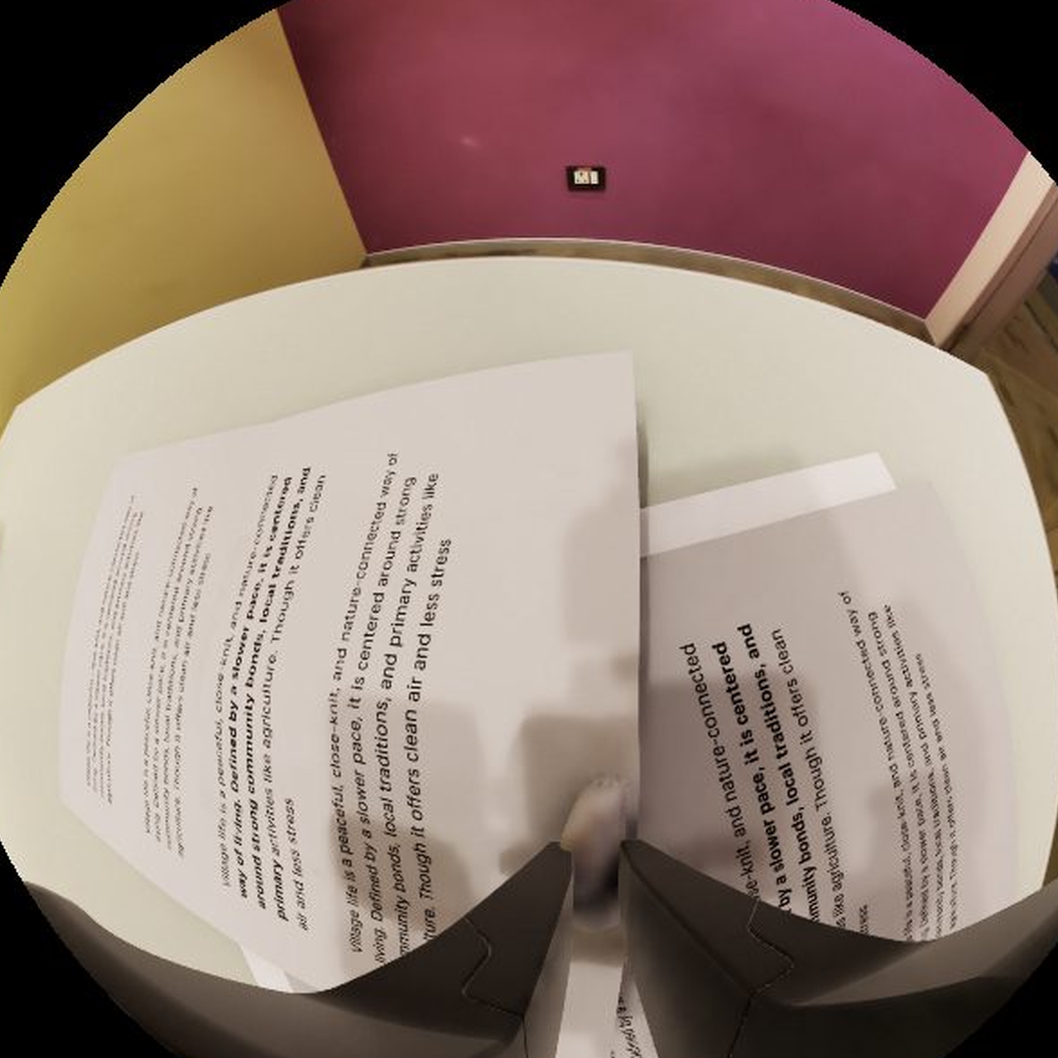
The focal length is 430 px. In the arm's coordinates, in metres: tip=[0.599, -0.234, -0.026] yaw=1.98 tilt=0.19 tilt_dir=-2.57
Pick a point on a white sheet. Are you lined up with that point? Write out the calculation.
White sheet: pixel (678, 521)
Spot straight below the gripper: (584, 817)
Offset right in the picture ≈ 0.031 m
Offset up in the picture ≈ 0.087 m
Picture right, in the arm's axes = (cos(yaw), sin(yaw)) = (cos(1.98), sin(1.98)) = (-0.398, 0.917)
Picture up, in the arm's axes = (-sin(yaw), cos(yaw)) = (-0.917, -0.398)
Move = offset right · picture right + offset up · picture up = 0.031 · (-0.398, 0.917) + 0.087 · (-0.917, -0.398) = (-0.092, -0.006) m
New position = tip + move = (0.599, -0.234) + (-0.092, -0.006) = (0.507, -0.240) m
Length of the move = √((-0.092)² + (-0.006)²) = 0.092 m
Lined up (within 0.02 m)? 0.092 ≥ 0.02, so no
